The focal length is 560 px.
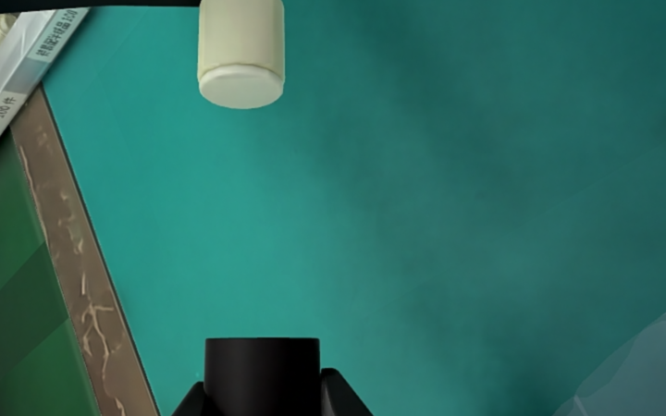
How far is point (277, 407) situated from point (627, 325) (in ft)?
0.411

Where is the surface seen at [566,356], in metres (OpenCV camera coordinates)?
(0.073, 0.046, 0.185)

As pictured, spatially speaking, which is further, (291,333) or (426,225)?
(291,333)

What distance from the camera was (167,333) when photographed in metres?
0.283

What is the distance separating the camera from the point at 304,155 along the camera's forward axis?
238mm

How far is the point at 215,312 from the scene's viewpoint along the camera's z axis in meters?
0.265

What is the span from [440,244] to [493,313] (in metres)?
0.029

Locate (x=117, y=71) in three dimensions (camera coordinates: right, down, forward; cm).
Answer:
(-12.4, -7.9, 30.9)

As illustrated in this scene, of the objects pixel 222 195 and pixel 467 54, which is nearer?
pixel 467 54

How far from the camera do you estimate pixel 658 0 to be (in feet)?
0.564

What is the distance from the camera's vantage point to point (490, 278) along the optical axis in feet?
0.646

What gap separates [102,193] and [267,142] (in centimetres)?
12.6

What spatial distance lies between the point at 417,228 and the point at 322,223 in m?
0.042

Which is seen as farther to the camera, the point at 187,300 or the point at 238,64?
the point at 187,300

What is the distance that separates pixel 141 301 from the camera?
29.4cm

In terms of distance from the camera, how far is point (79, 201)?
0.328m

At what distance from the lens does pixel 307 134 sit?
238mm
